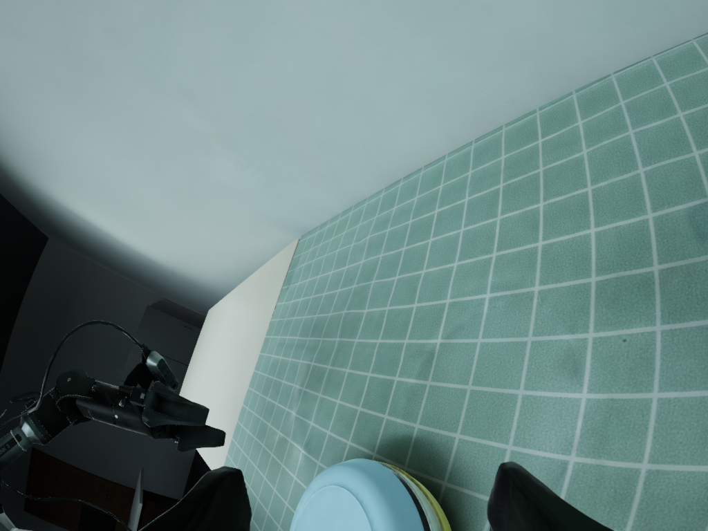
Of the two, the surface at 506,223 and the surface at 638,287, the one nearest the camera is the surface at 638,287.
Comparing the surface at 228,252 and the surface at 345,328, the more distant object is the surface at 228,252.
The surface at 344,260 lies at roughly 55.7 centimeters from the camera.
Measured from the camera, the surface at 291,119 is 45.7 centimeters away.
From where the picture was taken, the surface at 426,157 is about 45.1 centimeters away.
A straight line from the surface at 291,119 to the surface at 344,260 would be 23.2 centimeters long.
The straight-line distance between the surface at 345,328 and the surface at 506,223 is 24.9 centimeters.
